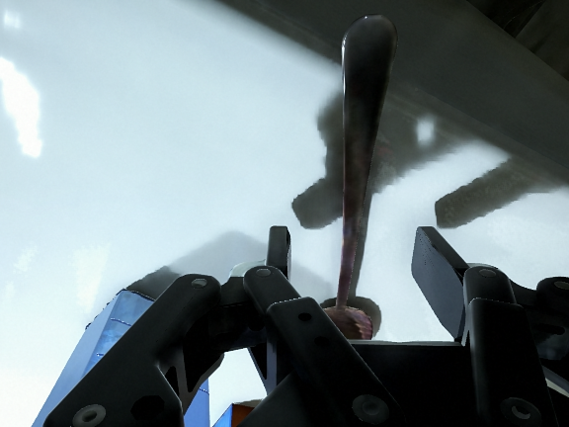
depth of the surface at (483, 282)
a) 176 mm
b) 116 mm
b
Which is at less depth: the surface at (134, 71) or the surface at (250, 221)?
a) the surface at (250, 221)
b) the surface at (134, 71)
b
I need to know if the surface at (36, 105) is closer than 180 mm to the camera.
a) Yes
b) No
a
